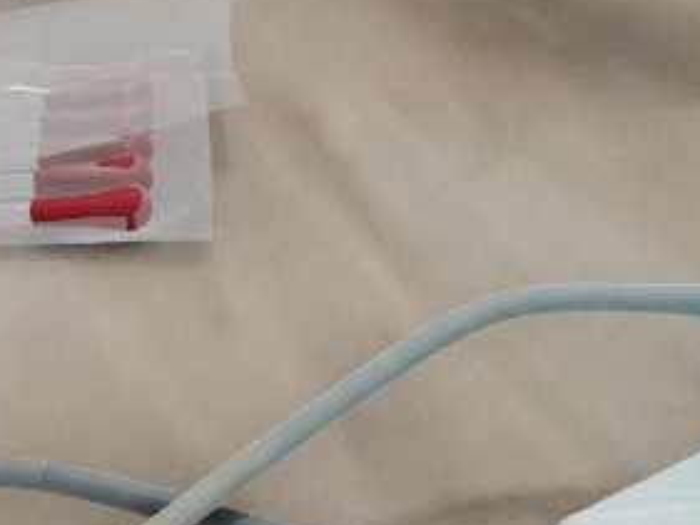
> Has the grey cable at pixel (534, 299) got more than 0.2m of space between it and the camera? Answer in JSON.
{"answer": true}
> distance from camera to the spot at (337, 3)? Answer in metres. Answer in JSON.
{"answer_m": 0.591}
> Say which is more distant from the camera: the spot at (489, 282) or the spot at (412, 481). Answer in JSON.
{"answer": "spot at (489, 282)"}
> Which one is more distant from the lens: the spot at (469, 33) or the spot at (571, 426)? Answer in JSON.
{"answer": "spot at (469, 33)"}
> Where along the depth axis is the spot at (673, 404), counting from the camera? Answer in metres. Answer in JSON.
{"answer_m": 0.422}
> Looking at this photo, what's the depth of the spot at (581, 357)? Answer in metres. Answer in JSON.
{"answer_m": 0.437}
